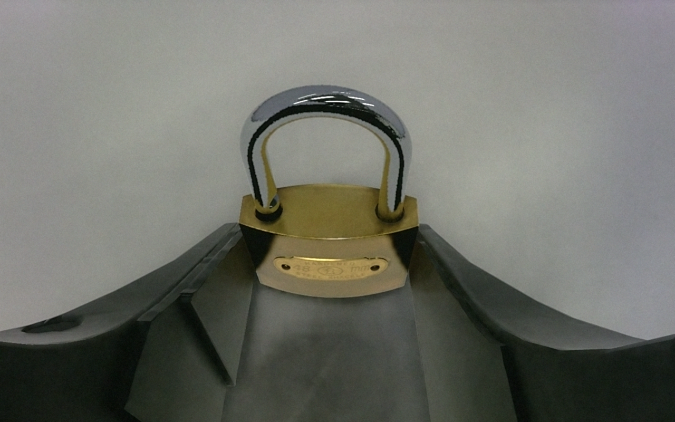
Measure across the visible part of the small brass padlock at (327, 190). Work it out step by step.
True span ≈ 3.8 cm
Edges: (251, 190), (405, 190)
Span in the image = 405 - 251 = 154 px
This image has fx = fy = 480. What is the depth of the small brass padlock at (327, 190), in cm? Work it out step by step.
Depth = focal length · true span / span in the image = 480 · 3.8 / 154 = 11.8 cm
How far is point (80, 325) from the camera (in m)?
0.076
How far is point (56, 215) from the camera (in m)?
0.166
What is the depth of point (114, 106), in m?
0.185
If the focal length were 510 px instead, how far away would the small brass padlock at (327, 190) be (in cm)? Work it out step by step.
Depth = focal length · true span / span in the image = 510 · 3.8 / 154 = 12.6 cm
